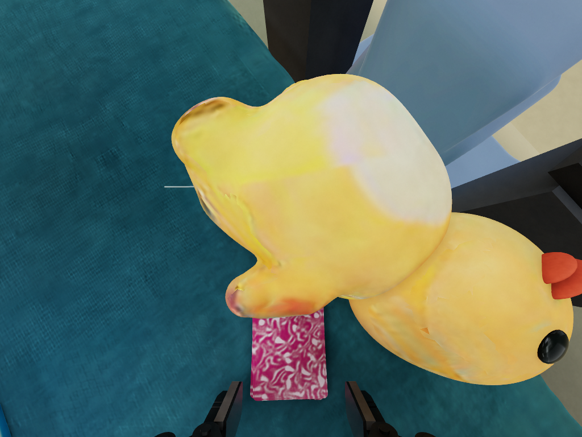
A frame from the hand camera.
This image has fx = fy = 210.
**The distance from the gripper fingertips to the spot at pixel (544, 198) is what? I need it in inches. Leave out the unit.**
11.1

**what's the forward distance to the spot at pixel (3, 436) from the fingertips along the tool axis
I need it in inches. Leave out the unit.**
0.7

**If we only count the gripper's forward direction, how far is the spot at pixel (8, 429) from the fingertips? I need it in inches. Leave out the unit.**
0.8

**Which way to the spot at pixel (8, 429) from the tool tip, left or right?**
left

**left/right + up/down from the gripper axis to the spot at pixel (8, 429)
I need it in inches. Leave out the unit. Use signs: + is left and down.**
[+8.5, +1.4]

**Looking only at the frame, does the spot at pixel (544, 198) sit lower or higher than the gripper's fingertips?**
higher

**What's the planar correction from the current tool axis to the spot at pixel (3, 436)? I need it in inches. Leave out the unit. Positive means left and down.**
[+8.5, +1.5]

